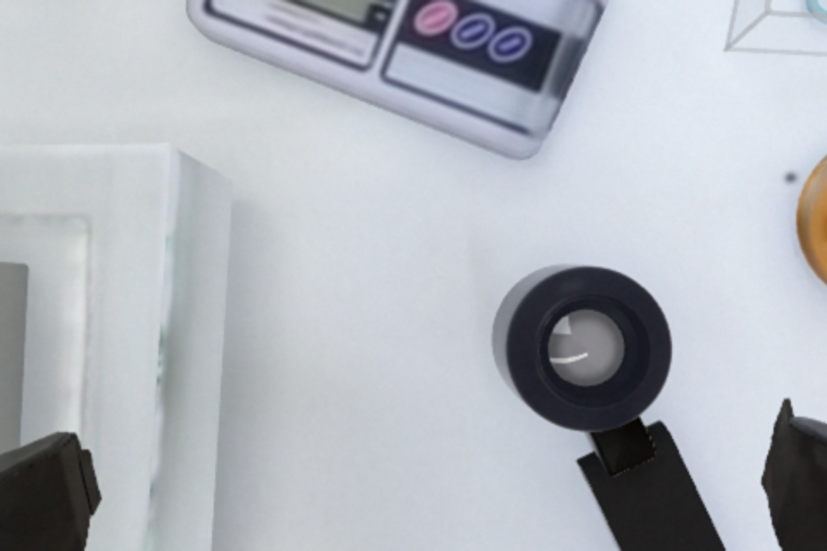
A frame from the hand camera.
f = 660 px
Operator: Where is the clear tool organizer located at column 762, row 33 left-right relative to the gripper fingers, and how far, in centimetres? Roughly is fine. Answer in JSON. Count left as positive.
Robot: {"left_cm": -11}
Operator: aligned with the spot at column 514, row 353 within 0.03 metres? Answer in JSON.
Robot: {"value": false}
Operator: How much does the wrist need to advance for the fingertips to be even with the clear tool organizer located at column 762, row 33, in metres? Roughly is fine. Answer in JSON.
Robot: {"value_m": 0.17}
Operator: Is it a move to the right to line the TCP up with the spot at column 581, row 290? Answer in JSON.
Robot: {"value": true}
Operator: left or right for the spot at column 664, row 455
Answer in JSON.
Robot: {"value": "right"}
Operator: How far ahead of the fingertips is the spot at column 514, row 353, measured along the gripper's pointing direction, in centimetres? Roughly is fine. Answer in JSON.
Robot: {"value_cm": 9}
